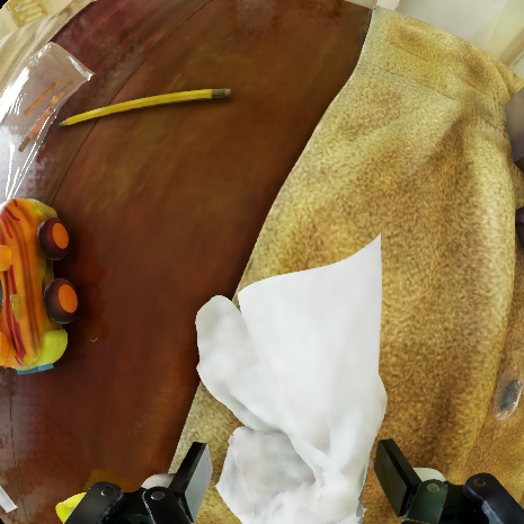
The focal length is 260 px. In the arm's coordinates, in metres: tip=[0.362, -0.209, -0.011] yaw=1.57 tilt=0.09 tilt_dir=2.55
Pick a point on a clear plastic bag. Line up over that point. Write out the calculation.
Clear plastic bag: at (34, 117)
Where the gripper would land: (291, 435)
Offset right in the picture ≈ -0.227 m
Offset up in the picture ≈ 0.226 m
Picture right, in the arm's axes = (cos(yaw), sin(yaw)) = (cos(1.57), sin(1.57)) = (0.001, 1.000)
Picture up, in the arm's axes = (-sin(yaw), cos(yaw)) = (-1.000, 0.001)
Move = offset right × picture right + offset up × picture up = -0.227 × (0.001, 1.000) + 0.226 × (-1.000, 0.001) = (-0.226, -0.227) m
New position = tip + move = (0.362, -0.209) + (-0.226, -0.227) = (0.136, -0.436) m
Length of the move = √((-0.226)² + (-0.227)²) = 0.320 m
Lined up already (within 0.02 m)? 0.320 ≥ 0.02, so no
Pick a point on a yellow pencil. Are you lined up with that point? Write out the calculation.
Yellow pencil: at (171, 98)
Where the gripper would land: (291, 435)
Offset right in the picture ≈ -0.087 m
Offset up in the picture ≈ 0.221 m
Picture right, in the arm's axes = (cos(yaw), sin(yaw)) = (cos(1.57), sin(1.57)) = (0.001, 1.000)
Picture up, in the arm's axes = (-sin(yaw), cos(yaw)) = (-1.000, 0.001)
Move = offset right × picture right + offset up × picture up = -0.087 × (0.001, 1.000) + 0.221 × (-1.000, 0.001) = (-0.221, -0.087) m
New position = tip + move = (0.362, -0.209) + (-0.221, -0.087) = (0.141, -0.296) m
Length of the move = √((-0.221)² + (-0.087)²) = 0.238 m
Lined up (within 0.02 m)? 0.238 ≥ 0.02, so no
